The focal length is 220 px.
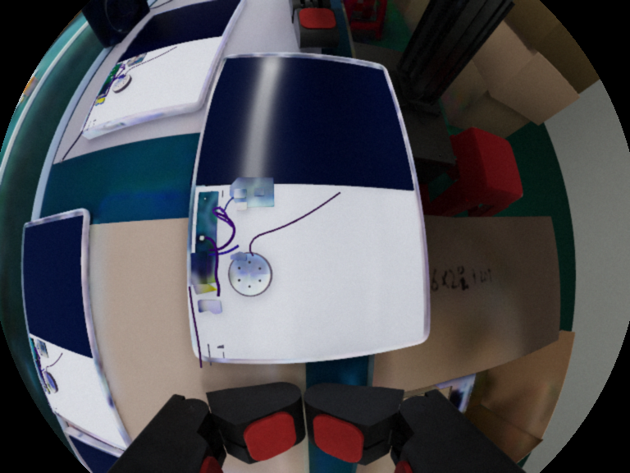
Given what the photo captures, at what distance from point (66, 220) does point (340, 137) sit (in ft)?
0.86

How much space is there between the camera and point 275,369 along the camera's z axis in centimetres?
13.2

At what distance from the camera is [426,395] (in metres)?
0.09

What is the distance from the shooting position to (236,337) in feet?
0.40

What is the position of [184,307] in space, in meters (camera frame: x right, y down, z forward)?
(-0.090, 0.049, 0.132)

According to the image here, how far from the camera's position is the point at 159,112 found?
0.14 metres

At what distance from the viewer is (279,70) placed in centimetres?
15.3

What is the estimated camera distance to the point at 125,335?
0.12 meters

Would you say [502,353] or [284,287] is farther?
[502,353]

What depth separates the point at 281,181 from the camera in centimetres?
13.8

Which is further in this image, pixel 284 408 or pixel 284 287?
pixel 284 287

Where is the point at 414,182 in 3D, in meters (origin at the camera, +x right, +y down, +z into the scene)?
(0.074, -0.040, 0.152)

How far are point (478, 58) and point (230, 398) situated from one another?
4.914 feet

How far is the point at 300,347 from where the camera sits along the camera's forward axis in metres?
0.12

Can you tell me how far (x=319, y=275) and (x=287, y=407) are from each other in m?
0.08

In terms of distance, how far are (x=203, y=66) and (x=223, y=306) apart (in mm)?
218

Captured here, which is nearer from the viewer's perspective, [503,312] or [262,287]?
[262,287]
